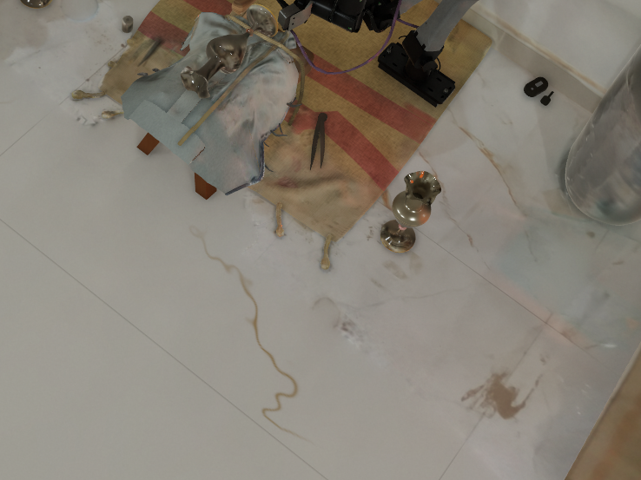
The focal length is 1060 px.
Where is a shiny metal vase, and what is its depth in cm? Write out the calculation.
Location: (421, 198)
Endpoints: (392, 203), (427, 220)
Span in pixels = √((427 − 392)² + (220 − 203)²) = 39 px
Physical span ≈ 8.5 cm
Distance from the camera = focal length × physical span ÷ span in pixels = 1060 × 8.5 ÷ 39 = 231.0 cm
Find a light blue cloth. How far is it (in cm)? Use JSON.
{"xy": [232, 164], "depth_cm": 227.7}
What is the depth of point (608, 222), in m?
2.557
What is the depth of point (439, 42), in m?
2.495
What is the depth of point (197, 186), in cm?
242.2
